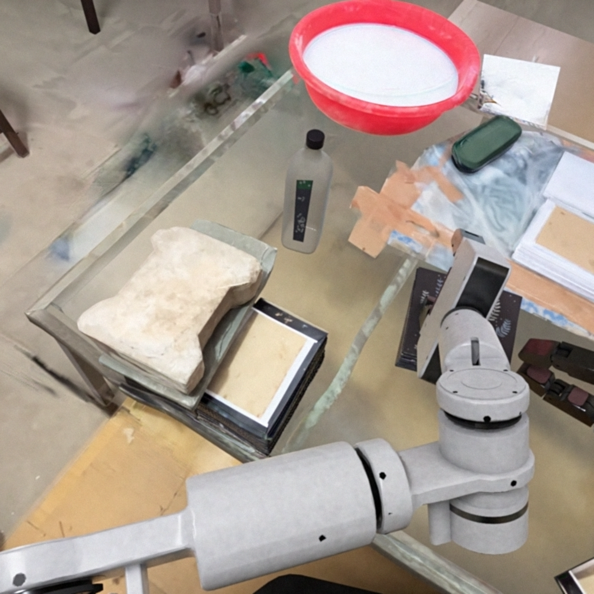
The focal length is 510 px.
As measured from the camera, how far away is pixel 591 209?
1053mm

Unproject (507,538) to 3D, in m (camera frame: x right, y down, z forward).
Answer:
(0.156, 0.179, 0.380)

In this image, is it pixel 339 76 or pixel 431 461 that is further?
pixel 339 76

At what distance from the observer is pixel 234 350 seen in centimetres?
69.5

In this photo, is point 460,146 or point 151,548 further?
point 460,146

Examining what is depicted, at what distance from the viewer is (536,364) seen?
765 mm

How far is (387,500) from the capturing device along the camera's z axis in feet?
1.135

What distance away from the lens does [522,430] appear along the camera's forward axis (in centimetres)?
36.6

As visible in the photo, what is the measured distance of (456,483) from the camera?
36.3 cm

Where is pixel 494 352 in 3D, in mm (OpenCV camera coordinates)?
(161, 46, 418)

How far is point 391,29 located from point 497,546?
121.7cm

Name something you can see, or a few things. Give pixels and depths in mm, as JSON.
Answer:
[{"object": "red basin", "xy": [408, 70], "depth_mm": 1178}, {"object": "paving stone", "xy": [163, 306], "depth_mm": 619}, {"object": "green rounded block", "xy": [475, 152], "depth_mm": 1085}, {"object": "translucent bottle", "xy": [313, 165], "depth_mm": 783}]

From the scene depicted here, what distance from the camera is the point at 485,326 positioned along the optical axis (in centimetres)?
46.5

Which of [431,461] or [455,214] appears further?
[455,214]

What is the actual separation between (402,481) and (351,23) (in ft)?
3.919

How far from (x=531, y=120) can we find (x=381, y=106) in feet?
1.360

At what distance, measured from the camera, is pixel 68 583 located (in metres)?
0.306

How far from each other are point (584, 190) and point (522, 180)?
129mm
